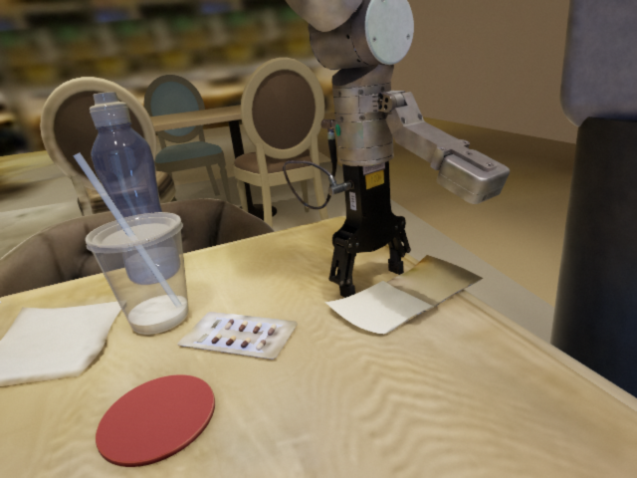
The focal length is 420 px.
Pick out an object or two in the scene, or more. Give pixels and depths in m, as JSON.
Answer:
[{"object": "clear plastic cup", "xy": [165, 301], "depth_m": 0.429}, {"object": "white napkin", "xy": [48, 346], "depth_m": 0.430}, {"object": "red coaster", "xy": [130, 428], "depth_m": 0.318}, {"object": "drinking straw", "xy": [81, 158], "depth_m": 0.395}, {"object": "curved rectangular packet", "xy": [408, 297], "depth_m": 0.445}]

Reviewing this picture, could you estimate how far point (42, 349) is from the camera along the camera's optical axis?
0.43 metres

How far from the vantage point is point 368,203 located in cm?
43.9

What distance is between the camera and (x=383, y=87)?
0.39 meters

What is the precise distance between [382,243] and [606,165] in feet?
0.72

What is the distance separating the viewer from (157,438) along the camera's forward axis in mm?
306

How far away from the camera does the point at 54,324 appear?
1.529 ft

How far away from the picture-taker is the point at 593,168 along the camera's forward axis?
0.39 metres

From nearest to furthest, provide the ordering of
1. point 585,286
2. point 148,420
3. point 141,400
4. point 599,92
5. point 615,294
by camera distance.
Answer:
point 148,420
point 141,400
point 599,92
point 615,294
point 585,286

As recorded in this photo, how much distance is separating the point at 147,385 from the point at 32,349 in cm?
15.9

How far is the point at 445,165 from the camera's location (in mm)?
336

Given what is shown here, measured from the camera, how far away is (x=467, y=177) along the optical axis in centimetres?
32.4

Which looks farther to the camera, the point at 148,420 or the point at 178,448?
the point at 148,420

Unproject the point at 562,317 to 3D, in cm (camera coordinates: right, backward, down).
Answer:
(27.3, -47.1, 8.7)

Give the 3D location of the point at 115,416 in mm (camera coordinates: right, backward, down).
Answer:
(-159, -331, 140)

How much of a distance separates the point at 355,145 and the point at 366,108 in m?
0.04

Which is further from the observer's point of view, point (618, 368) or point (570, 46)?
point (618, 368)

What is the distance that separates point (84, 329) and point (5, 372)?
0.08m
